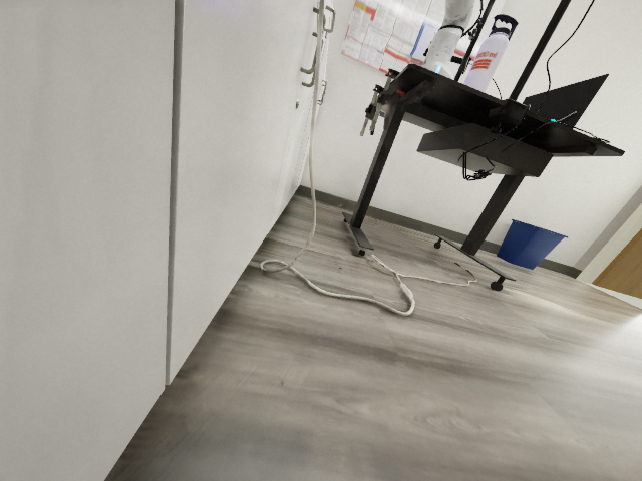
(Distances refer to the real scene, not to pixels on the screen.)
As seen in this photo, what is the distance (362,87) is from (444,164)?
984 millimetres

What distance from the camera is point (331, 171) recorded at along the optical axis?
1.839 metres

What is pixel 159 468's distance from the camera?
22.3cm

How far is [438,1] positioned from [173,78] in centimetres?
226.5

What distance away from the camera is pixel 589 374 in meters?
0.629

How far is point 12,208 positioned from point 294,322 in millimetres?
458

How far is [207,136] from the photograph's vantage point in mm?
151

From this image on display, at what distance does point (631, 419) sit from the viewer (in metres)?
0.504

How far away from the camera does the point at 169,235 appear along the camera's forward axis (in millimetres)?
144

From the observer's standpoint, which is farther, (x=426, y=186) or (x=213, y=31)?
(x=426, y=186)

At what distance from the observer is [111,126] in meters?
0.084

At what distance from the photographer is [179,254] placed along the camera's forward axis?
155mm

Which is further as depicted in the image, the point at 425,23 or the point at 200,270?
the point at 425,23

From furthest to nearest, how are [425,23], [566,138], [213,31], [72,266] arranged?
[425,23]
[566,138]
[213,31]
[72,266]

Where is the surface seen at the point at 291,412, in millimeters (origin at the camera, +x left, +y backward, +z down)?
(45, -307, 261)

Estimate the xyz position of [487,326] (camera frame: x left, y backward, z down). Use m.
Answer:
(-0.588, -0.716, 0.304)

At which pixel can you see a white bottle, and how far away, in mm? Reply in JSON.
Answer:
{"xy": [486, 61], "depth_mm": 763}

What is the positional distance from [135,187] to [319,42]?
1.564 feet
